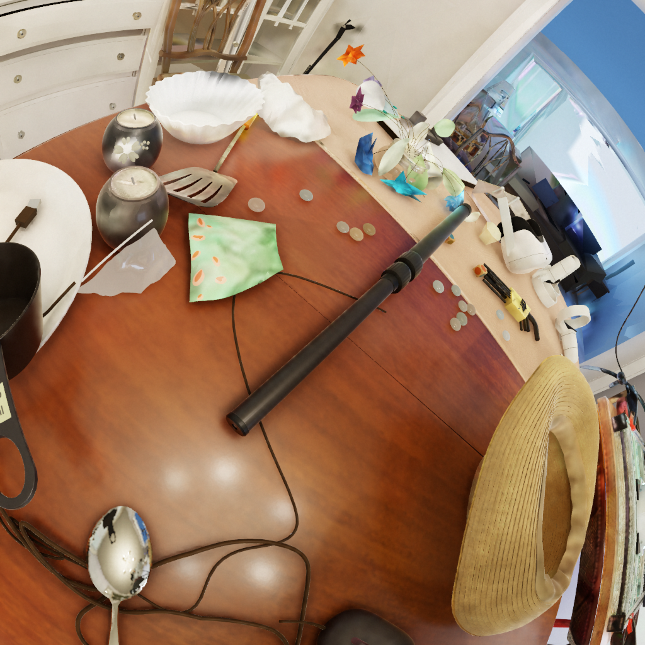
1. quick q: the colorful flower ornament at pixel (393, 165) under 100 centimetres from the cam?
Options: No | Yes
Yes
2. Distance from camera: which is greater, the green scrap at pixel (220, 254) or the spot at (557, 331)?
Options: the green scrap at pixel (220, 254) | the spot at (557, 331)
the spot at (557, 331)
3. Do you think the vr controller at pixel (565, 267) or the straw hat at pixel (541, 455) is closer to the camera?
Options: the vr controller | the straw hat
the straw hat
